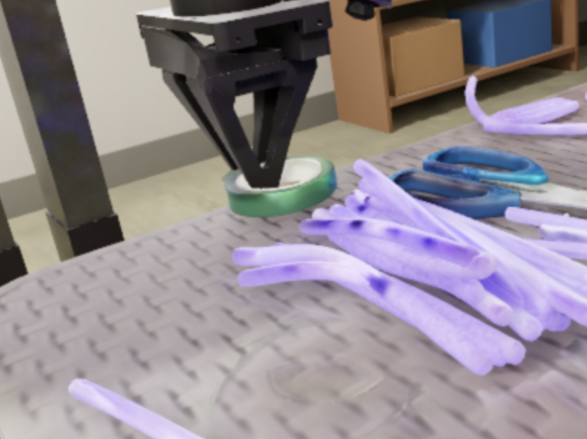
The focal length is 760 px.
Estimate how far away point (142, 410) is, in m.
0.24
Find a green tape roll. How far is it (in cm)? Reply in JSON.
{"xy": [246, 200], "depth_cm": 38.9}
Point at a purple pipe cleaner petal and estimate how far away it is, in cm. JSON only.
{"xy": [509, 123], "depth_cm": 49.1}
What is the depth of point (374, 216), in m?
0.35
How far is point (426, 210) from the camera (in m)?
0.32
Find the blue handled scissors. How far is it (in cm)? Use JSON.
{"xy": [463, 182], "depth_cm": 39.2}
